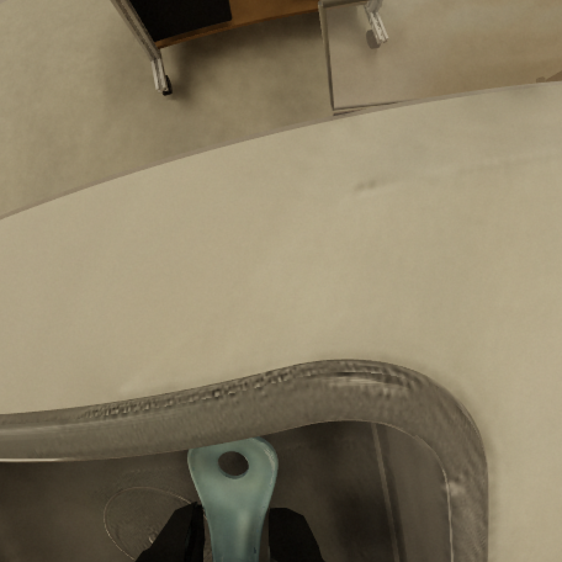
Camera-to-surface at (520, 312) range? A rough figure will do.

Its depth is about 8 centimetres.

Camera-to-surface at (468, 497) range? A rough figure will do.

Its depth is about 8 centimetres.

Camera-to-surface at (424, 419) range? A rough figure will do.

Its depth is about 8 centimetres.

Camera-to-surface at (78, 175) range? A rough figure will do.

Its depth is about 74 centimetres.

Camera-to-surface at (83, 314) range? A rough figure will do.

Its depth is about 8 centimetres.

Camera-to-surface at (160, 345) range? A rough figure will do.

Its depth is about 8 centimetres.

